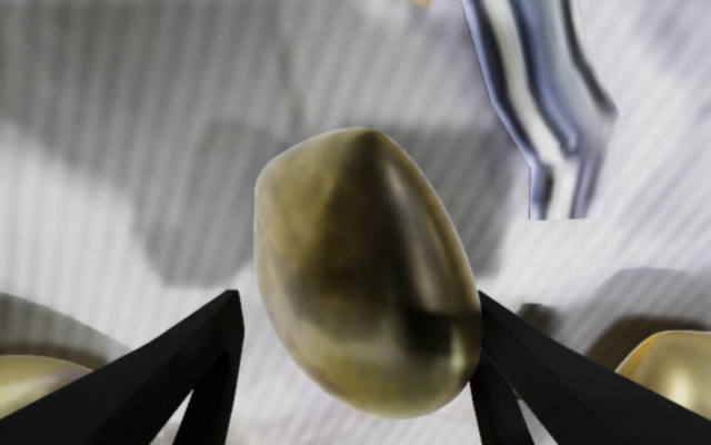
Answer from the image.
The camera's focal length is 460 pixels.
greater camera distance (the surface at <97, 244>, the gold ornament at <339, 207>): The surface at <97, 244>
the surface at <589, 126> vs the surface at <457, 297> nearer camera: The surface at <457, 297>
further back: the surface at <36, 316> or the surface at <436, 145>: The surface at <36, 316>
the surface at <207, 159> depth estimate: 126 mm
camera range to the surface at <420, 122>: 123 mm
distance from the surface at <36, 316> to the gold ornament at <339, 207>: 121 mm
